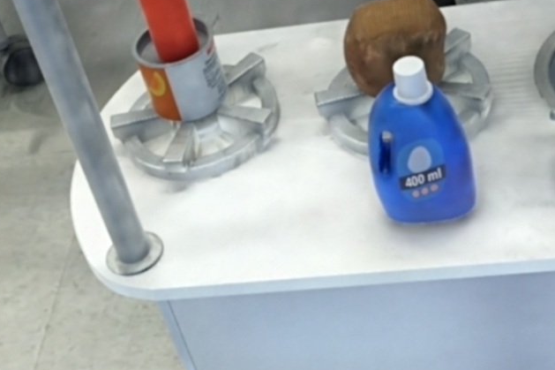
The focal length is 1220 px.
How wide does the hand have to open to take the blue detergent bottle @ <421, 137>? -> roughly 6.9 centimeters
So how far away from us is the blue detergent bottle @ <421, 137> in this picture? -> Close to 80.6 centimeters.
